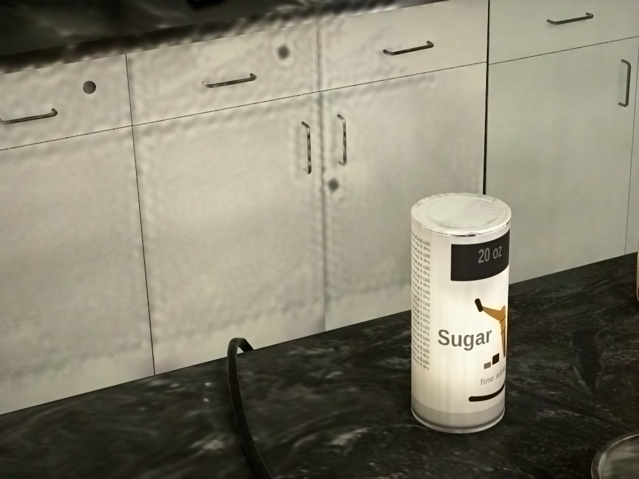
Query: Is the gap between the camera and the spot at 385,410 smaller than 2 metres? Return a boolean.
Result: True
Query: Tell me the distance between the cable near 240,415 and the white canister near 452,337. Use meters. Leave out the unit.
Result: 0.187
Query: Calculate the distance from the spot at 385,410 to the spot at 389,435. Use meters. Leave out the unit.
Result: 0.038
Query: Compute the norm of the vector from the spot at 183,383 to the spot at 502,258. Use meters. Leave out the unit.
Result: 0.312
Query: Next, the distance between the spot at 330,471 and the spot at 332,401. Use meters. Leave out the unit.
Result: 0.103
